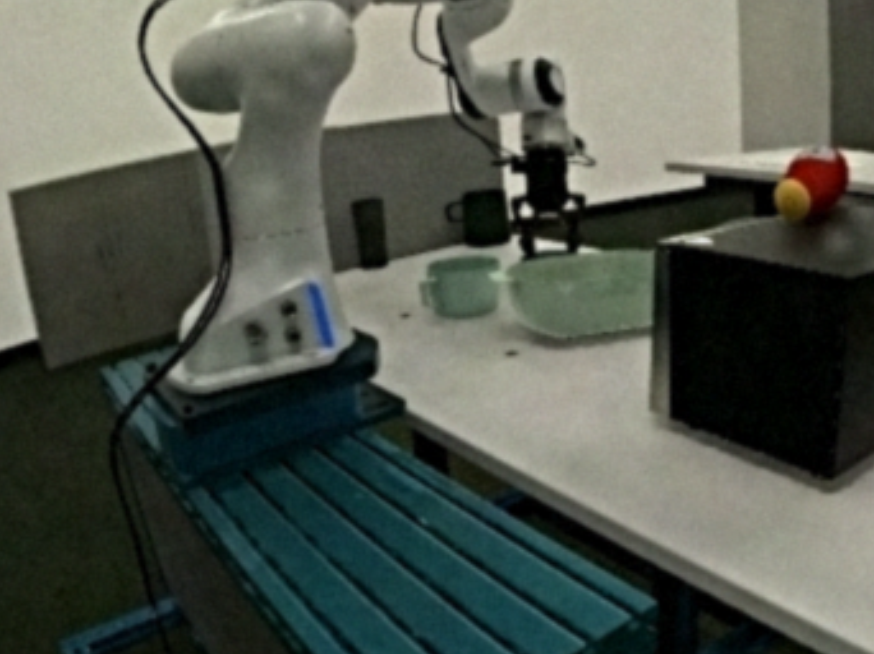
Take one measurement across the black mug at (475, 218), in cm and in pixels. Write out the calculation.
Physical size ~ 15.0 cm
Edges: (447, 218), (511, 218)
Size in pixels = 511 - 447 = 64 px
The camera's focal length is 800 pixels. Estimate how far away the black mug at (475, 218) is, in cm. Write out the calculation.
Depth = focal length * physical size / size in pixels = 800 * 15.0 / 64 = 187.5 cm
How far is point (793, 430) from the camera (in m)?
0.724
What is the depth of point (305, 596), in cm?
61.8
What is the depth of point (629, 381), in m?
1.003
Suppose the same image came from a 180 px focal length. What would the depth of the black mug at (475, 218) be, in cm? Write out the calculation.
Depth = focal length * physical size / size in pixels = 180 * 15.0 / 64 = 42.2 cm
